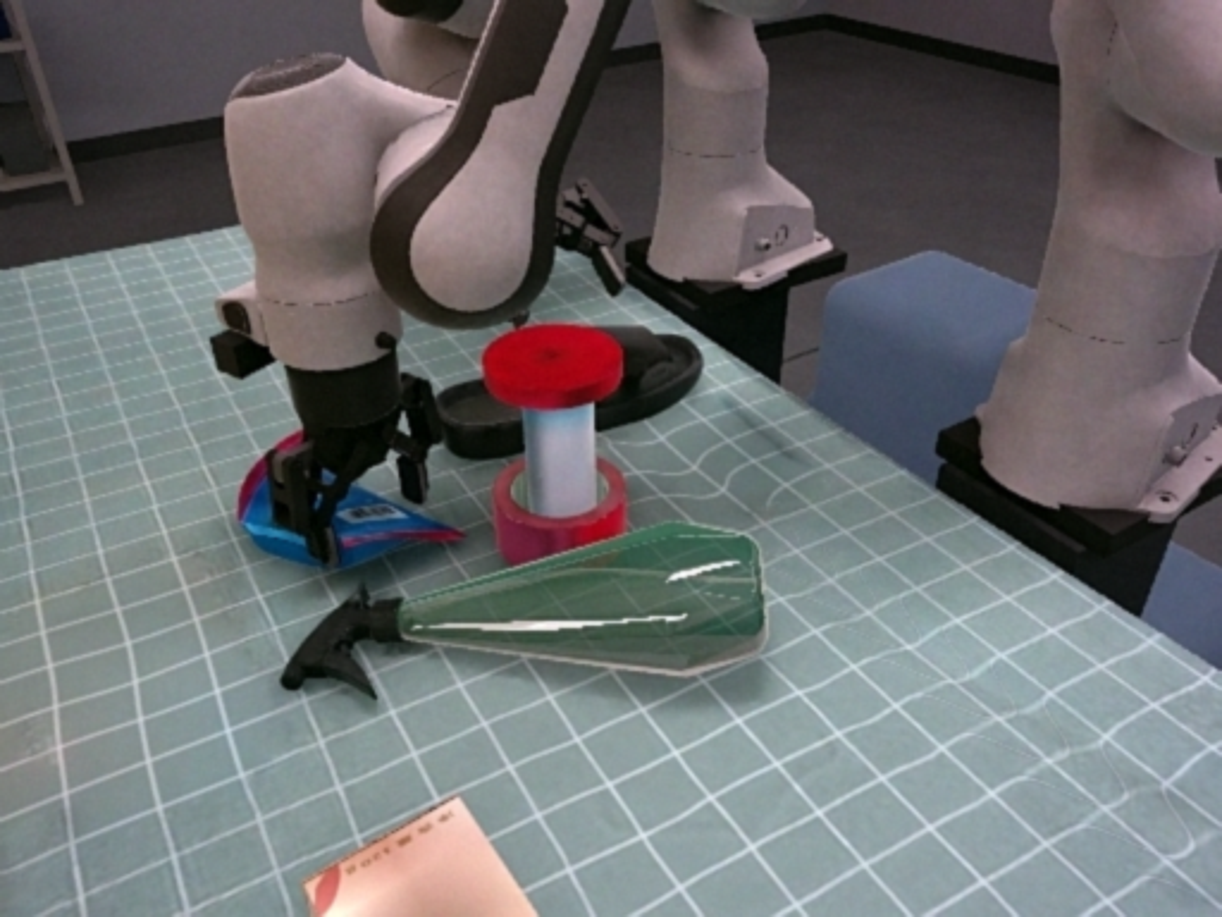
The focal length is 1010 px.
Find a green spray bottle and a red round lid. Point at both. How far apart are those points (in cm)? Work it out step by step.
Green spray bottle: pixel (569, 602), depth: about 63.2 cm
Red round lid: pixel (540, 354), depth: about 70.0 cm
Gap across the image: about 16.4 cm
Depth gap = 70.0 - 63.2 = 6.8 cm
Distance = sqrt(gap across the image^2 + depth gap^2) = sqrt(16.4^2 + 6.8^2) = 17.8 cm
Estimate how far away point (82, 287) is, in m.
1.18
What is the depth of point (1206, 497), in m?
0.82
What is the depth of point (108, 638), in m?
0.70
